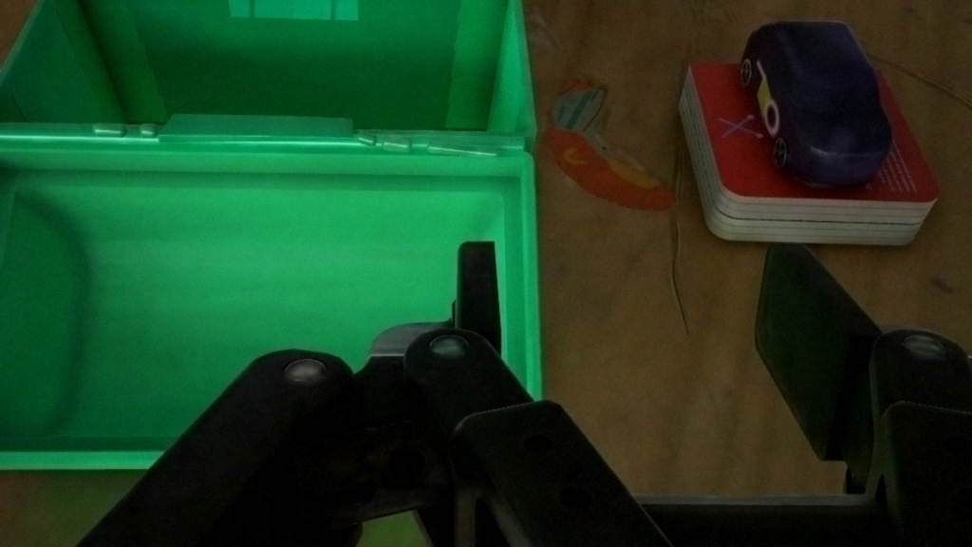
Sighting down the gripper, is point (638, 21) within 2.2 cm of that line? Return a boolean. false
how far till the fingertips are even with the dark toy car near (814, 66)
[cm] 12.8
How far do I need to slide sideways to line up with the dark toy car near (814, 66) (cm)? Count left as positive. -7.8
Move the jaws to point at point (80, 127): how far each way (cm)? Positive means left and up. 12.5, 1.0
Is point (763, 219) on the left or right of the gripper as seen in the photo? right
What forward distance along the gripper's axis separates the fingertips from point (763, 219) (cm)? 11.6
what is distance of point (638, 21) to the camera
[cm] 37.9
